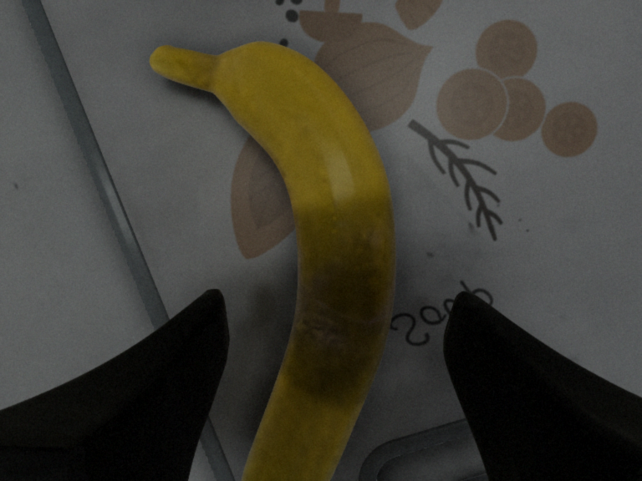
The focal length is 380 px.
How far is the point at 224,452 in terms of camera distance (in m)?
0.163

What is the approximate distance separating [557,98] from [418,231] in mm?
70

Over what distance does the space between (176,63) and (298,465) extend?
141 mm

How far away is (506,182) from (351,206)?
69 mm

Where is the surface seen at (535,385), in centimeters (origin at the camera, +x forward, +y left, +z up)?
(6.8, -3.8, -2.6)

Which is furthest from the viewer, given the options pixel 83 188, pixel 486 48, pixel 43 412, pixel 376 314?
pixel 83 188

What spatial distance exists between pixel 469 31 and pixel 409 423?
0.154 m

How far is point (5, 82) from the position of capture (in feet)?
0.542

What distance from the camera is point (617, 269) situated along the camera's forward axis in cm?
14.5

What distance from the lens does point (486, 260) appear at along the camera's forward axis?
0.486 ft

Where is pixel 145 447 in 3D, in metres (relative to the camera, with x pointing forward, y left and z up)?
(0.064, 0.029, -0.034)

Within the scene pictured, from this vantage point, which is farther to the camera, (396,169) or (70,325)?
(70,325)

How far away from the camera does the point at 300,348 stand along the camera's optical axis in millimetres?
124

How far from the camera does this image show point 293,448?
0.408ft

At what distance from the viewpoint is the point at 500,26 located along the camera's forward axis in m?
0.140

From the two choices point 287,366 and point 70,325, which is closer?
point 287,366

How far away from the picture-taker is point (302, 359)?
0.405 feet

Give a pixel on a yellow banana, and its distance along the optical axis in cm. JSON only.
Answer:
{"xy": [256, 81], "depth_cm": 11.8}
